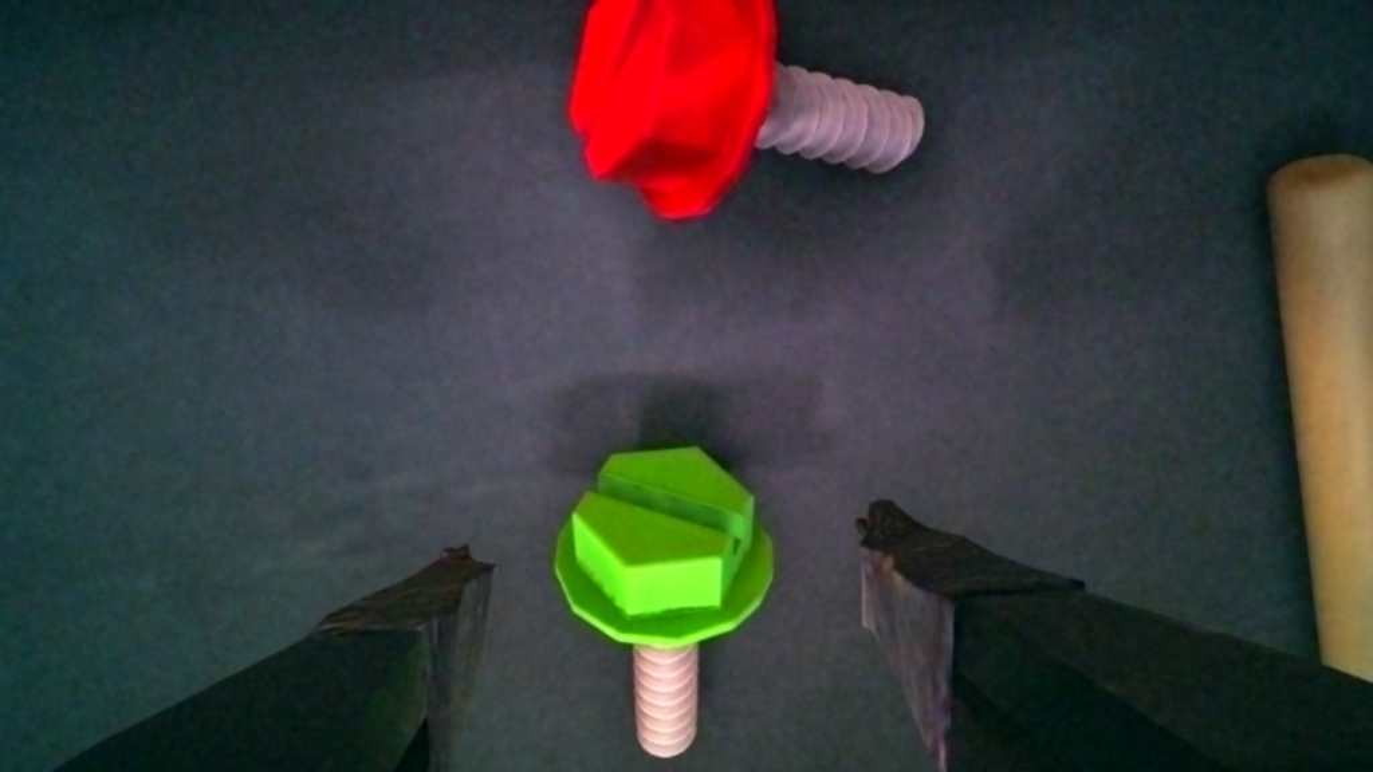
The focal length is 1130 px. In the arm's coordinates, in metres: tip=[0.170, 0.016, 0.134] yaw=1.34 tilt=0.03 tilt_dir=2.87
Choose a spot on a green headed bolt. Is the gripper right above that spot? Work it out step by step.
Green headed bolt: at (625, 572)
Where the gripper would land: (658, 412)
Gap right in the image ≈ -0.006 m
Gap up in the image ≈ -0.009 m
Image right, in the arm's axes = (cos(yaw), sin(yaw)) = (cos(1.34), sin(1.34)) = (0.229, 0.973)
Image up, in the arm's axes = (-sin(yaw), cos(yaw)) = (-0.973, 0.229)
Move = gap right * image right + gap up * image up = -0.006 * (0.229, 0.973) + (-0.009) * (-0.973, 0.229) = (0.007, -0.008) m
New position = tip + move = (0.170, 0.016) + (0.007, -0.008) = (0.177, 0.008) m
Distance to move = sqrt(0.007^2 + (-0.008)^2) = 0.011 m
Lined up (within 0.02 m)? 0.011 < 0.02, so yes
